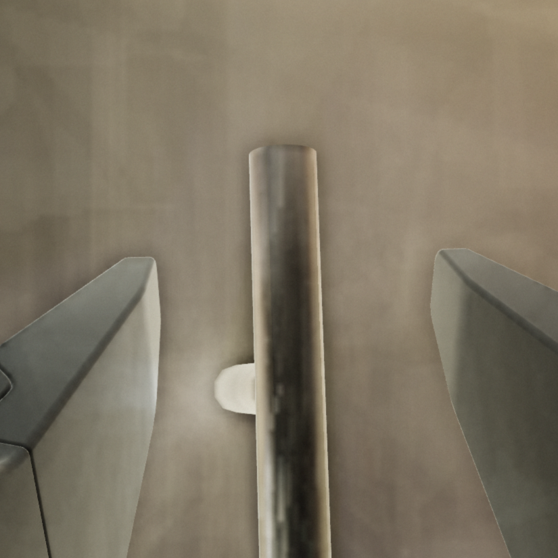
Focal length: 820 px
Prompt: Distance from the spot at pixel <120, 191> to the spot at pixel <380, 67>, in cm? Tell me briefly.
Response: Roughly 5.6 cm.

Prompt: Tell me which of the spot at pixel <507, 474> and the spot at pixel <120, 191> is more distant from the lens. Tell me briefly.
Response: The spot at pixel <120, 191>, it's more distant.

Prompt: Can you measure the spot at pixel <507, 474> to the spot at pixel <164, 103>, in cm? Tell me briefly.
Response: 8.7 cm

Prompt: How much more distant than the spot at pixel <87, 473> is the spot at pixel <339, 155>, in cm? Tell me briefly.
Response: The spot at pixel <339, 155> is 7.6 cm farther back.

